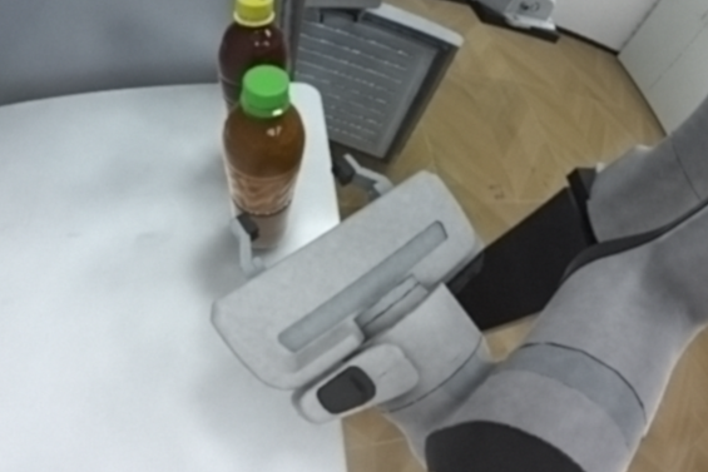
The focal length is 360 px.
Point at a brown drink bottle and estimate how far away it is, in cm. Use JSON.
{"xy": [271, 155], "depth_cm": 23.9}
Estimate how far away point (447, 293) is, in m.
0.22
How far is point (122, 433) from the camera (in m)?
0.28
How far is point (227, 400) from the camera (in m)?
0.32
